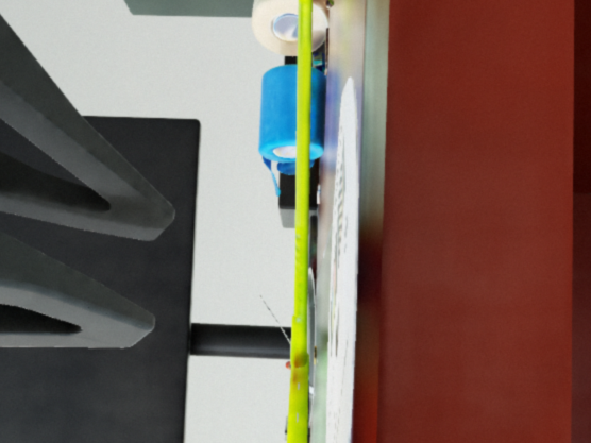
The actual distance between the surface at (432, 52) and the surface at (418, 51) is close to 0.003 m.
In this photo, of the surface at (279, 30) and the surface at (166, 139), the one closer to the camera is the surface at (279, 30).
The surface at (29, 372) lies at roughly 0.795 m from the camera.
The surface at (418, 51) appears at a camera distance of 0.171 m.
